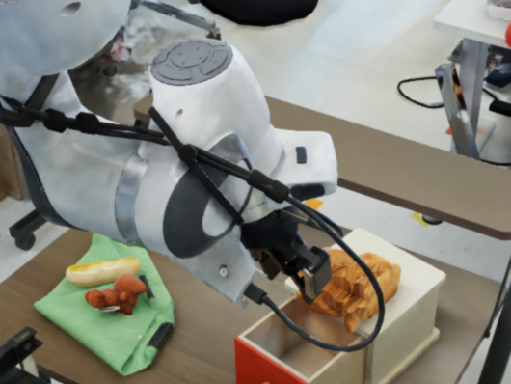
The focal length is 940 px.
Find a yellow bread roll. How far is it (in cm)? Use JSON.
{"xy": [96, 269], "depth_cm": 129.0}
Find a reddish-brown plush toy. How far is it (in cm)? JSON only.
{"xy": [122, 292], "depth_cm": 123.2}
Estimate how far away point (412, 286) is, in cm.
117.1
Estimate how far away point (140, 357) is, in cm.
120.2
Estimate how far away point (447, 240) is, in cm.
253.8
